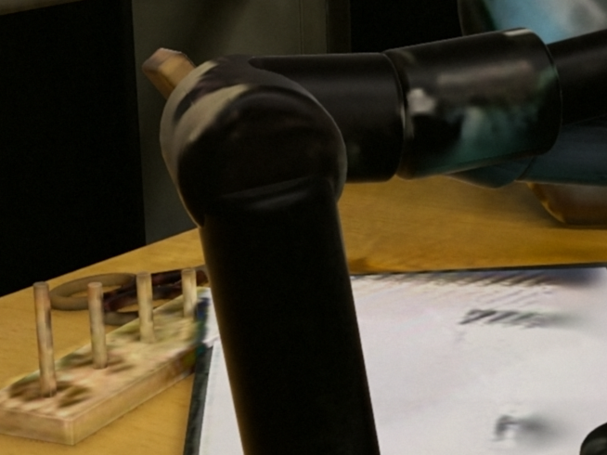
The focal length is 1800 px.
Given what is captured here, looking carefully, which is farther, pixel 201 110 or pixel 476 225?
pixel 476 225

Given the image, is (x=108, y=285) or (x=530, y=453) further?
(x=108, y=285)

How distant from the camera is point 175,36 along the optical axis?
4.555 feet

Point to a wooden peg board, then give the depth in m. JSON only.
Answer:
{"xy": [64, 389], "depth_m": 0.836}

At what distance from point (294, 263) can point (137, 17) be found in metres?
1.121

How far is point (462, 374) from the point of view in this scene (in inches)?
33.31

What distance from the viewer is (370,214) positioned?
1.185 m

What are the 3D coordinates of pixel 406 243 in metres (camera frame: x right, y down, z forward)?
(0.064, 0.010, 1.113)

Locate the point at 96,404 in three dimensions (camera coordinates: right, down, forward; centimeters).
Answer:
(-9.4, 8.0, 81.7)

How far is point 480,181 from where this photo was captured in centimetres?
34.2

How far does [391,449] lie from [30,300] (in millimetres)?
332

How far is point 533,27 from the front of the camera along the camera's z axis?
1094 millimetres

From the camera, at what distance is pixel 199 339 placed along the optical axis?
90.2 centimetres

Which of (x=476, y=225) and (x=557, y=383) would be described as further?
(x=476, y=225)

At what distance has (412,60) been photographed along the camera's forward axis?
32.5 cm

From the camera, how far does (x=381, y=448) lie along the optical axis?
760 mm

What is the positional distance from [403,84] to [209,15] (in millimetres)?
1054

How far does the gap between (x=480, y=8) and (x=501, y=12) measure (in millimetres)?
15
